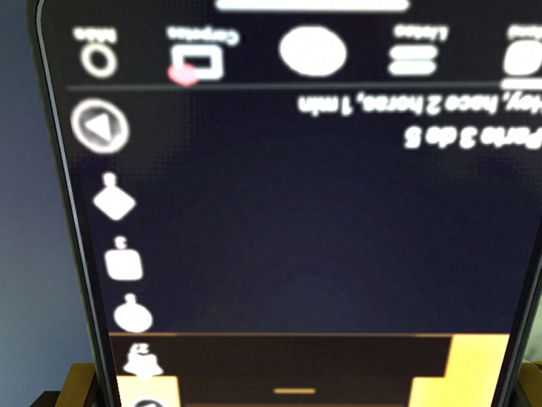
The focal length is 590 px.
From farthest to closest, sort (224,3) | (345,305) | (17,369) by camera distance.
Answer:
(17,369) → (345,305) → (224,3)

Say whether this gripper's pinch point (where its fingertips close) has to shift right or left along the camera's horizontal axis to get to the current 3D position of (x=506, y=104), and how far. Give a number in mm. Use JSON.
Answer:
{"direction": "right", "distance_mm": 25}

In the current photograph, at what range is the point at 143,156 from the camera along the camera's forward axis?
84mm

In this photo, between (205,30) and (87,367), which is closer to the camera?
(205,30)

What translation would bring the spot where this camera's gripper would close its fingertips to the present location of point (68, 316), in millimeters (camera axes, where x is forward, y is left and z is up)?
(70, 73, 1)

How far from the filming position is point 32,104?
0.533 feet

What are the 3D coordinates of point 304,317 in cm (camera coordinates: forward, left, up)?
(9.9, -0.6, -1.9)

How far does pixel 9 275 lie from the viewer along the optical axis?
18.6 cm

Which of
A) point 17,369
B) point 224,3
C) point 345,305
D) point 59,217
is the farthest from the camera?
point 17,369

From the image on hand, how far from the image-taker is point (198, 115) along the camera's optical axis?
0.08 m

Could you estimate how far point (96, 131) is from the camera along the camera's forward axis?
0.270ft

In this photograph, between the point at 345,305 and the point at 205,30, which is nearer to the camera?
the point at 205,30

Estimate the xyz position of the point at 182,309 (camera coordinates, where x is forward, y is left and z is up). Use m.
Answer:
(0.098, 0.015, -0.018)

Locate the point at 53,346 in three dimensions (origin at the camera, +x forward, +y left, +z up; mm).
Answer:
(199, 74, -48)

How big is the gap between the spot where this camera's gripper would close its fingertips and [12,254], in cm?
10.7

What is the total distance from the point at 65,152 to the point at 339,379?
0.200 ft

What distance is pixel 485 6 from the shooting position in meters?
0.07

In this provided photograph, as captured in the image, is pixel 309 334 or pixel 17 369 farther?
pixel 17 369

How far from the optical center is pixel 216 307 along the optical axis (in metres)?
0.10

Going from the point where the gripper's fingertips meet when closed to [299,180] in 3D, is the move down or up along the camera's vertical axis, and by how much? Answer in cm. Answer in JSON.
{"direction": "up", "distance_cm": 4.1}

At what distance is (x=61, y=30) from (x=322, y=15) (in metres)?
0.03

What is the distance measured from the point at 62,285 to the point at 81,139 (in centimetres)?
11.8

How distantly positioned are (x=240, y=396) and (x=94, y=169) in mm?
51

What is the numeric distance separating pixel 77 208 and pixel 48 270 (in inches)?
4.24

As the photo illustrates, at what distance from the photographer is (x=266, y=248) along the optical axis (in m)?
0.09

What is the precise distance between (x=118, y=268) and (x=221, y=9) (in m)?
0.04

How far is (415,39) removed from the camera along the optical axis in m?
0.08
